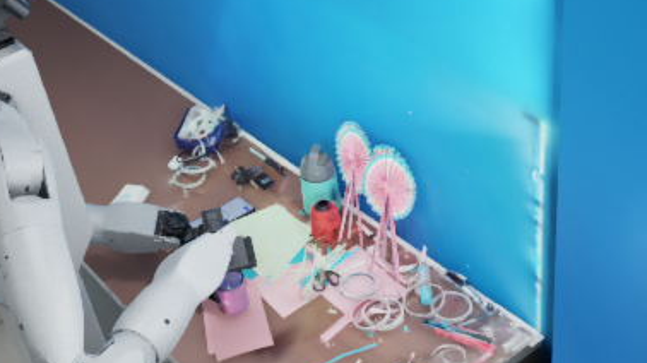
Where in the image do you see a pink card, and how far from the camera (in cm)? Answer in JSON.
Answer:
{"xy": [346, 307], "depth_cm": 212.5}

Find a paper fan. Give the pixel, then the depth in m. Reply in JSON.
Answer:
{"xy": [399, 177], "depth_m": 2.098}

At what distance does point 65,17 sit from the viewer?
350.7 centimetres

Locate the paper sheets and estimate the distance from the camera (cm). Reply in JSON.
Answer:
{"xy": [274, 295], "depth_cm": 218.6}

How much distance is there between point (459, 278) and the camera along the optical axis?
2.156m

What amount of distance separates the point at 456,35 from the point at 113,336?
2.669 feet

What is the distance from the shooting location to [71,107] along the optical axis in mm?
2987

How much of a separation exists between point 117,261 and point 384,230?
0.673 metres

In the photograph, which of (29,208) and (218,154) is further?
(218,154)

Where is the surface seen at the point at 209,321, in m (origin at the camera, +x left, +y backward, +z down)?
(0.255, -2.137, 0.313)

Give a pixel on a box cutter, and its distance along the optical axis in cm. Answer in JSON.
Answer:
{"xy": [481, 339], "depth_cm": 197.4}

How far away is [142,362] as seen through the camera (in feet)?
4.988

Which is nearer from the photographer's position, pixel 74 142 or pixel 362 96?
pixel 362 96

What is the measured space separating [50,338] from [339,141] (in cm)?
98.1

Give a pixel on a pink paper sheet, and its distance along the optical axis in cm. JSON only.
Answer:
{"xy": [242, 331], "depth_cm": 210.0}

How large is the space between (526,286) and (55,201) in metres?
0.954

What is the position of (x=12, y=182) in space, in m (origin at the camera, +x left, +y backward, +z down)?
(0.511, -1.567, 0.001)

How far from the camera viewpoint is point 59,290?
149.3 centimetres

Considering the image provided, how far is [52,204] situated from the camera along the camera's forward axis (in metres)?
1.568

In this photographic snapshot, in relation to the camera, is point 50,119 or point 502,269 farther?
point 502,269

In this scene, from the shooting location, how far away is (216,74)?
272.7 centimetres

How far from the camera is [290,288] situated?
2.198m
